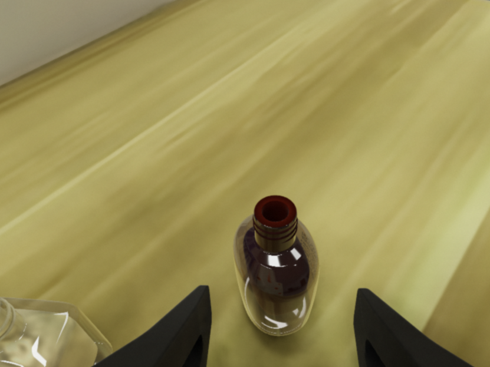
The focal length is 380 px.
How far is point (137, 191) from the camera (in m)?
0.187
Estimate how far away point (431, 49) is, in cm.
26.0
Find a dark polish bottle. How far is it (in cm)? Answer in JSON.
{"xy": [280, 256], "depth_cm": 11.1}
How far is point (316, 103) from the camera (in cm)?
22.6
